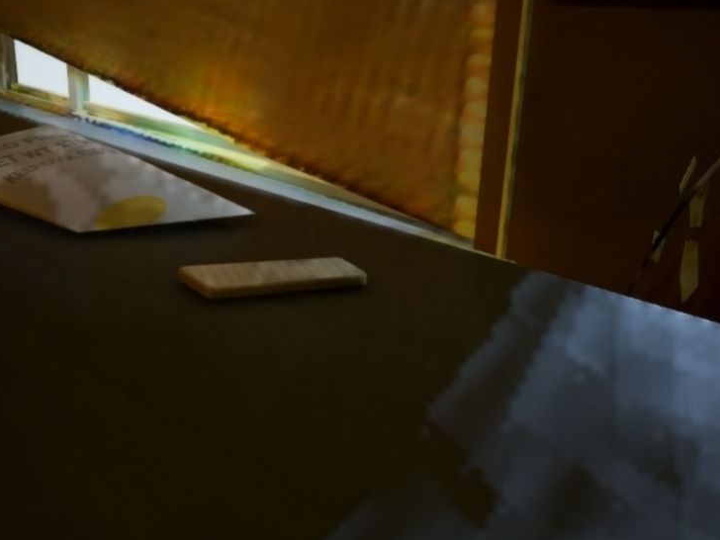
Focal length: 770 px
In this image, which is closer: the spot at [627, 35] or the flat white packet seen at [46, 168]? the flat white packet seen at [46, 168]
what depth is the spot at [181, 283] at 39.8 centimetres
How far would I have to move to get from the flat white packet seen at [46, 168] to the spot at [627, 35] in a straight line? 72.8 centimetres
what depth is the spot at [193, 437] at 25.9 centimetres
Is the spot at [303, 510] nearer to the camera than the spot at [621, 50], or the other way round? the spot at [303, 510]
How far does the spot at [543, 456] lie from the point of view of this shot? 25.8 centimetres
how far away is the spot at [16, 125] from the camera in this shot 83.8 centimetres
